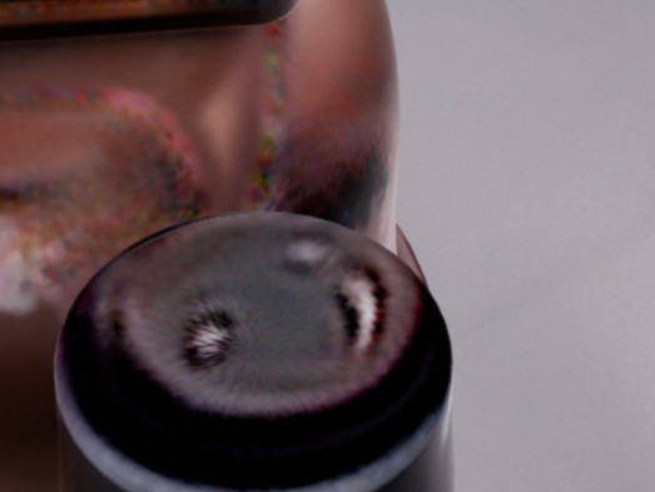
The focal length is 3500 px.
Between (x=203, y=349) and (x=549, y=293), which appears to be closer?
(x=203, y=349)

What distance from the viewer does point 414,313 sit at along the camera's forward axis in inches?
21.82

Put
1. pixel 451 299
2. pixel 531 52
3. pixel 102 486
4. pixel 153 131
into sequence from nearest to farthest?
pixel 102 486 → pixel 153 131 → pixel 451 299 → pixel 531 52

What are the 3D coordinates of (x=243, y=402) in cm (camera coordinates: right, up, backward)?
(-1.3, -2.4, -54.1)

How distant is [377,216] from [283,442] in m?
0.144

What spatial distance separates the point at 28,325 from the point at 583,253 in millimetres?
279

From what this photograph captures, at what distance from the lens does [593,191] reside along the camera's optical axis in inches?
34.69

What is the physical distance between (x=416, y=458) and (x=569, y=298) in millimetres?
321

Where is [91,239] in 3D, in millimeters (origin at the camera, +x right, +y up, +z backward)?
(-42, 1, -617)

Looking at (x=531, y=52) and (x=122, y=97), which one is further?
(x=531, y=52)

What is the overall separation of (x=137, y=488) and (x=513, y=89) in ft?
1.277

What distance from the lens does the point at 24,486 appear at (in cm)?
62.6

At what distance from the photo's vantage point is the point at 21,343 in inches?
24.13

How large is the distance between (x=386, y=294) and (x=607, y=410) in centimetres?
28.3

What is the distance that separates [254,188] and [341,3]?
2.02 inches

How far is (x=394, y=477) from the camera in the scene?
53.6 cm

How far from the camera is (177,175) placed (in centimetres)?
62.6

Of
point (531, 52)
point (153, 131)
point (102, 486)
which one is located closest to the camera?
point (102, 486)

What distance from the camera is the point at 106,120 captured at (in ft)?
2.044

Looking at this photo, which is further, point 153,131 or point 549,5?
point 549,5

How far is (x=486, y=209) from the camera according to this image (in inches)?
34.53

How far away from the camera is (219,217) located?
0.569m

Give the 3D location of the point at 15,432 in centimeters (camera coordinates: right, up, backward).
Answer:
(-5.5, -3.3, -61.8)
